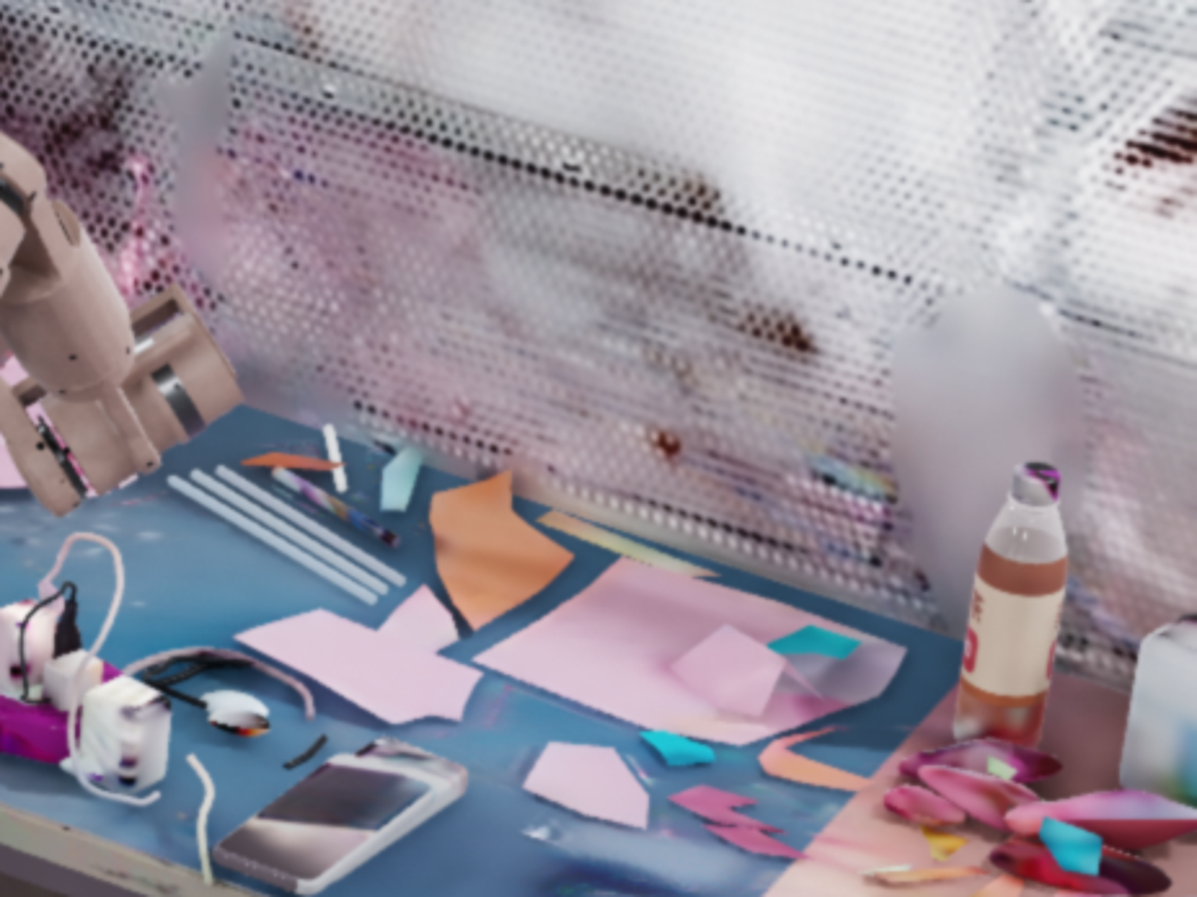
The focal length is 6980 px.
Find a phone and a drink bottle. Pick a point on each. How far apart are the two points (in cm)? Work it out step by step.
Phone: at (324, 823), depth: about 428.2 cm
Drink bottle: at (1004, 606), depth: about 444.1 cm
Difference in the image plane: about 45.5 cm
Depth difference = 444.1 - 428.2 = 15.9 cm
Total distance = sqrt(difference in the image plane^2 + depth difference^2) = sqrt(45.5^2 + 15.9^2) = 48.2 cm
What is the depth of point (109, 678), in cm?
441.8
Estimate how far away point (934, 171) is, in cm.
453.8
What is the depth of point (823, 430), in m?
4.64
